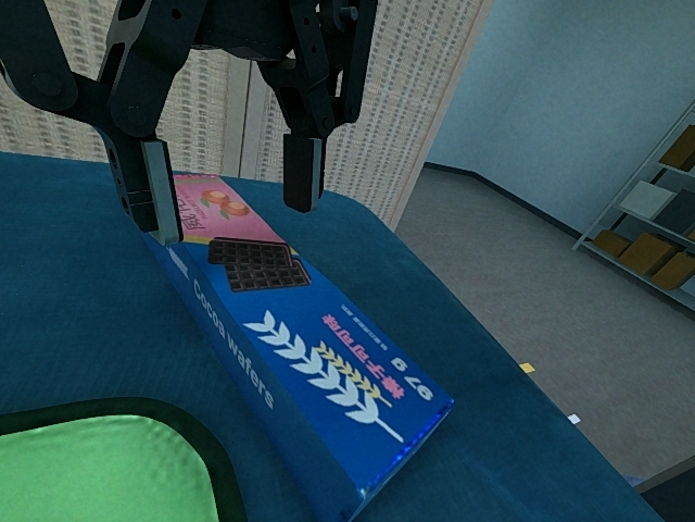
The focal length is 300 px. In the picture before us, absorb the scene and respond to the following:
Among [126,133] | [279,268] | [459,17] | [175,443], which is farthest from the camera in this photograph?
[459,17]

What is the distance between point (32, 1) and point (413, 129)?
2.519 feet

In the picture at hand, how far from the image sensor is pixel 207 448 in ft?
0.385

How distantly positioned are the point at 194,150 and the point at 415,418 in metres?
0.603

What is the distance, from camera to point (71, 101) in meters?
0.079

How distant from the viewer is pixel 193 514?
101 millimetres

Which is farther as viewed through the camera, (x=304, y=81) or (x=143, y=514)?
(x=304, y=81)

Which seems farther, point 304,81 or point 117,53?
point 304,81

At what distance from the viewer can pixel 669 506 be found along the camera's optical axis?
243 millimetres

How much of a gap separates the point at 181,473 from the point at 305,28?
17.0cm

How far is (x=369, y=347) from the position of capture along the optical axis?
0.129 m

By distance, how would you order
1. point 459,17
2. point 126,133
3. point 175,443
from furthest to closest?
point 459,17, point 175,443, point 126,133

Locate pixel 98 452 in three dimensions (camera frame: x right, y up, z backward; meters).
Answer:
(-0.089, -0.068, -0.107)

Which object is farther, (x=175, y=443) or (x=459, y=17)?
(x=459, y=17)

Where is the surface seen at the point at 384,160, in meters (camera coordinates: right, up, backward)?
(0.095, 0.254, -0.765)

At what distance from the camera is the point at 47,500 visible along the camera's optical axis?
94 millimetres

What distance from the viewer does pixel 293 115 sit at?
0.489 feet

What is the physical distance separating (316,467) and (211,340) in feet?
0.276

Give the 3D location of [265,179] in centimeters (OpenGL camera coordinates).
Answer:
(-17.4, 17.2, -64.2)

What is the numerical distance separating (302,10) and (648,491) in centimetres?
41.8

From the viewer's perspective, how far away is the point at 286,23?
0.368ft

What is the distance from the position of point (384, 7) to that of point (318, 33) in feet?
1.898

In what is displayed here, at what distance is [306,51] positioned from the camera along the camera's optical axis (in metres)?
0.118
